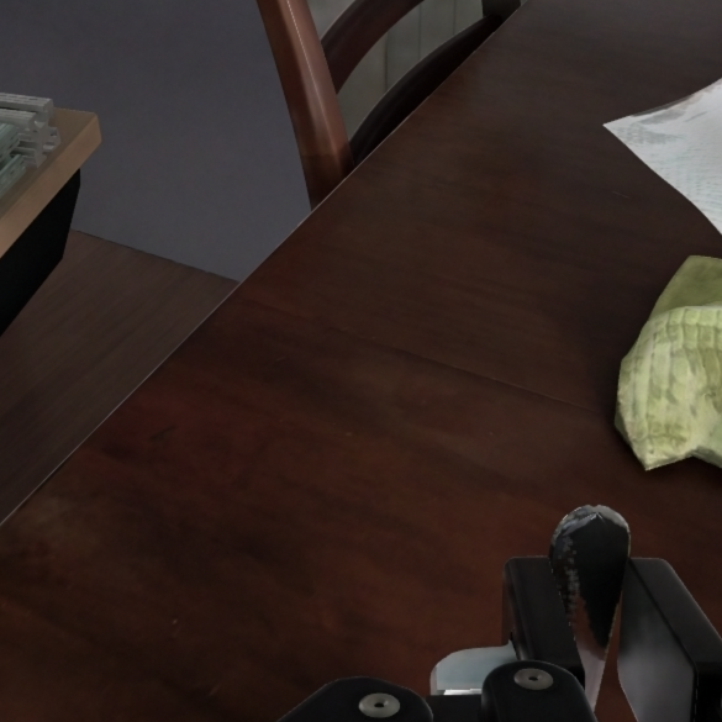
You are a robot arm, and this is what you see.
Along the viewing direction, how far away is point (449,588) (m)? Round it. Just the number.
0.47
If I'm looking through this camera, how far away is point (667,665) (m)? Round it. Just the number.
0.14
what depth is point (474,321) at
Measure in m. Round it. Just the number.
0.61
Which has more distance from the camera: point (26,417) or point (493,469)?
point (26,417)
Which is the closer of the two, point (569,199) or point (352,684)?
point (352,684)
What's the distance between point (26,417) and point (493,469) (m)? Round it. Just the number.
1.29
